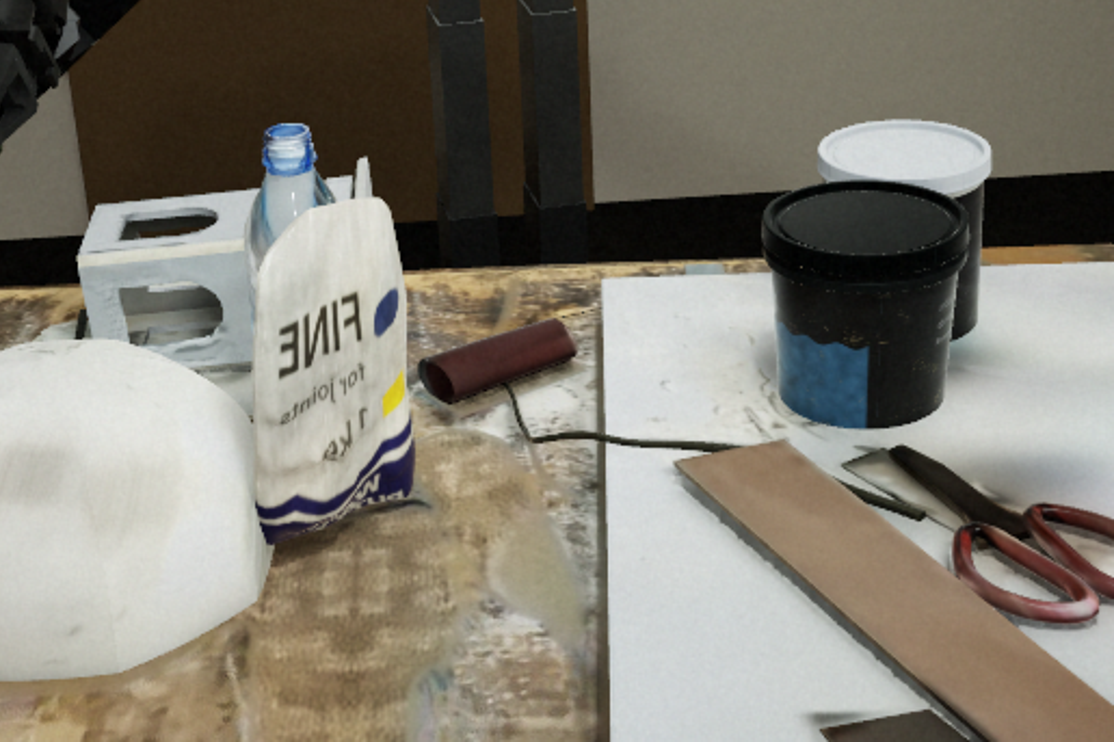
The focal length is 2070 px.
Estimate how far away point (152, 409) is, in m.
1.187
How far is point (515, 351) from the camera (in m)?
1.439
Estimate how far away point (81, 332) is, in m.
1.564
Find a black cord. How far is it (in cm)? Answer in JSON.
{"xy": [671, 444], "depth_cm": 127.3}
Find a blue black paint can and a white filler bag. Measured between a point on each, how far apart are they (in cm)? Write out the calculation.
Blue black paint can: pixel (823, 327), depth: about 125.8 cm
White filler bag: pixel (332, 258), depth: about 119.2 cm
Gap in the image plane: about 29.8 cm
Depth gap = 125.8 - 119.2 = 6.6 cm
Total distance = sqrt(gap in the image plane^2 + depth gap^2) = sqrt(29.8^2 + 6.6^2) = 30.5 cm
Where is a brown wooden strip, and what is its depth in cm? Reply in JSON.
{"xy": [1006, 693], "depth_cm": 101.2}
